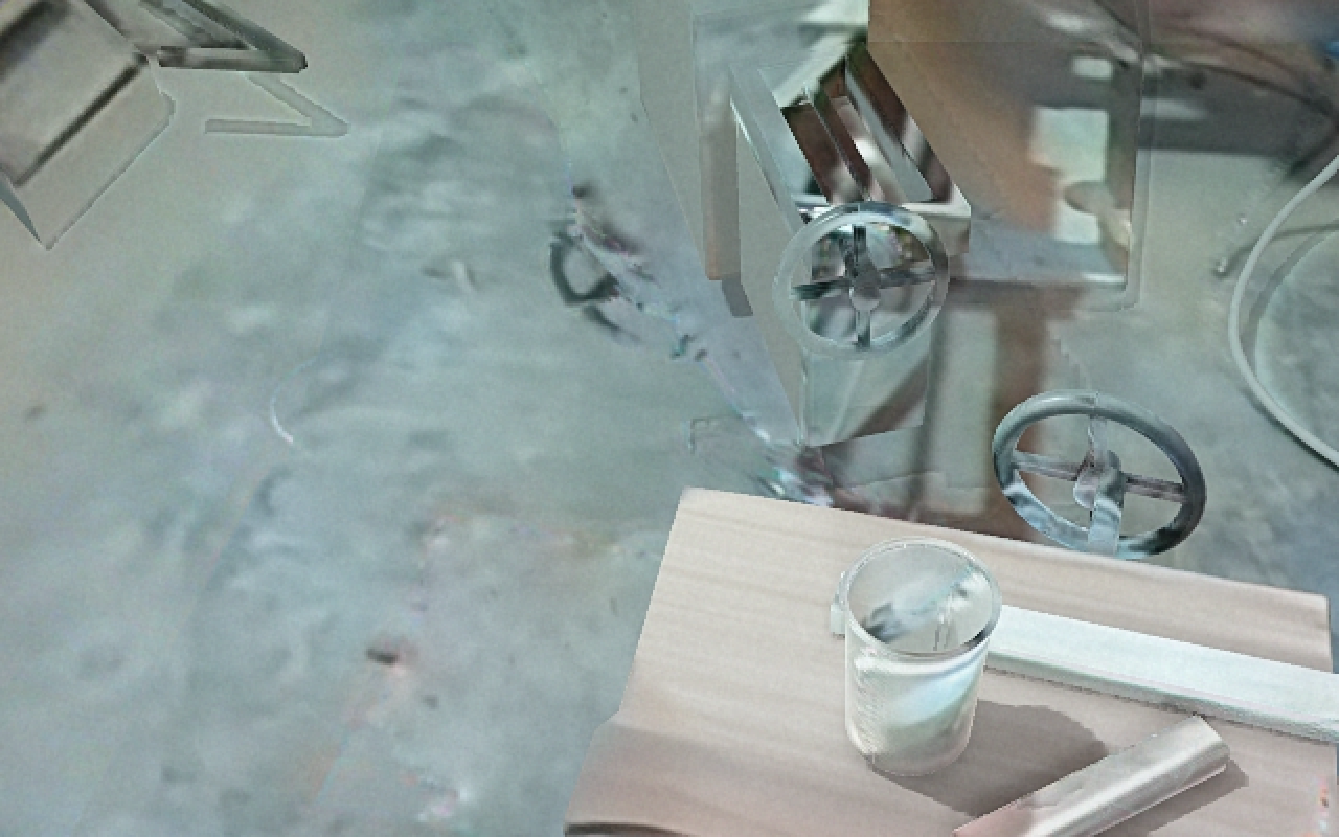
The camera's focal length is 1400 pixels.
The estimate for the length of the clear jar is 0.181 meters.
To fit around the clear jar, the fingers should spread 0.098 meters.
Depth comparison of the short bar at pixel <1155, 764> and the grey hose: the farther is the grey hose.
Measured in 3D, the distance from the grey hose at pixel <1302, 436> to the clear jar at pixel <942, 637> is 1.096 meters.
